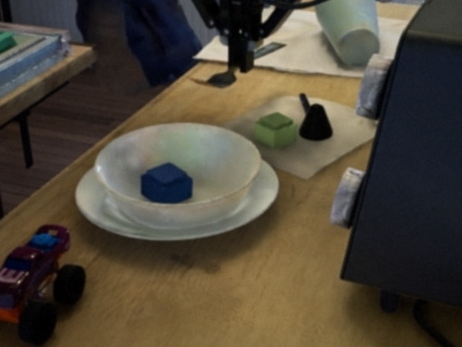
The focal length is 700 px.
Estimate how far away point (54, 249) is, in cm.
47.5
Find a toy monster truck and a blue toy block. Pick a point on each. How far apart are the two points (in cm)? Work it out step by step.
Toy monster truck: pixel (34, 327), depth ≈ 43.8 cm
Blue toy block: pixel (154, 181), depth ≈ 59.2 cm
Offset across the image ≈ 9.0 cm
Depth offset = 59.2 - 43.8 = 15.4 cm
Straight-line distance = √(offset across the image² + depth offset²) = √(9.0² + 15.4²) = 17.8 cm
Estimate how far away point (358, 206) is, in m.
0.46
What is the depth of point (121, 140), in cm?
61.4
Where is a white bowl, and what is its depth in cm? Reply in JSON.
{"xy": [197, 149], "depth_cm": 64.3}
